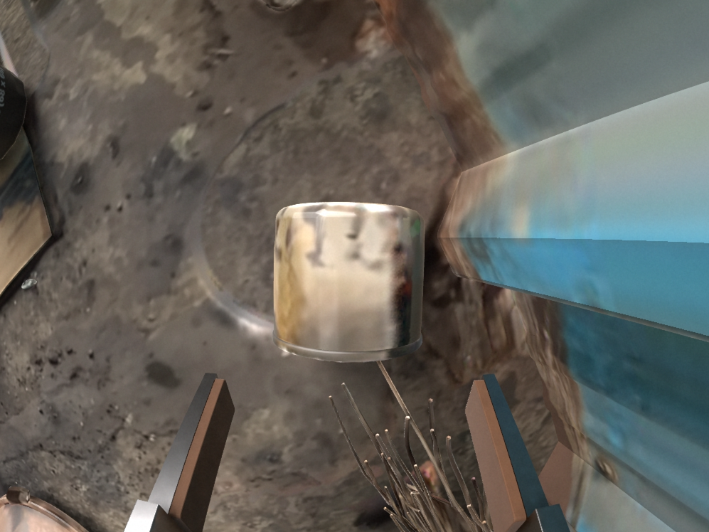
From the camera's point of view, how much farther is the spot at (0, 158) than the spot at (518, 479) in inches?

3.2

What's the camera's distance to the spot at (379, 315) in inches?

5.4

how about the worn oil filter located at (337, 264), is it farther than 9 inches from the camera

No

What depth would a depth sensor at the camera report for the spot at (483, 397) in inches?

3.9

